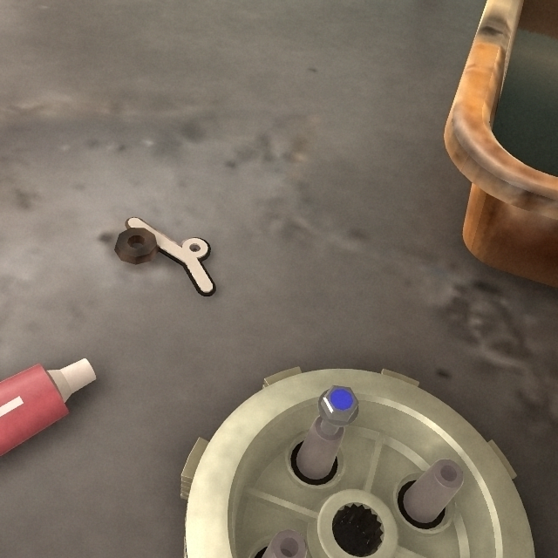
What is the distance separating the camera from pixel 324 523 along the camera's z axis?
199 mm

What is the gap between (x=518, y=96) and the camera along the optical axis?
0.331 m

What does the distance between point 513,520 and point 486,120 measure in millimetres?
148

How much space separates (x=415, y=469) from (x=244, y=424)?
0.065 m

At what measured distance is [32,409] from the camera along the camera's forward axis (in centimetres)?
21.9

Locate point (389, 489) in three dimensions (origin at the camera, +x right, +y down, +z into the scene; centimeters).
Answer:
(3.8, 7.3, 21.8)

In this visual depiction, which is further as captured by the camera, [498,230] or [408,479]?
[498,230]

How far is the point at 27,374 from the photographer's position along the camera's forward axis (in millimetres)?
227

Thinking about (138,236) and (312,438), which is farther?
(138,236)

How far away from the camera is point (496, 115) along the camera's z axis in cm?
31.8

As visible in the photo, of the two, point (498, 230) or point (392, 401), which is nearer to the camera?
point (392, 401)

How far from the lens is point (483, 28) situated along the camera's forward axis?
0.967 ft

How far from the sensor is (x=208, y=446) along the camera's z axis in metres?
0.202

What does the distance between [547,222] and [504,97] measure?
10.1 cm

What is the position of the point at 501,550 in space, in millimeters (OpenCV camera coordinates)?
(67, 82, 191)

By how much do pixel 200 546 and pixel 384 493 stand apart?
6.8cm

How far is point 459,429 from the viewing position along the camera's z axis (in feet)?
0.705

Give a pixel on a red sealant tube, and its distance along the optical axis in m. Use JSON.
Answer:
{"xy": [31, 404], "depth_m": 0.220}
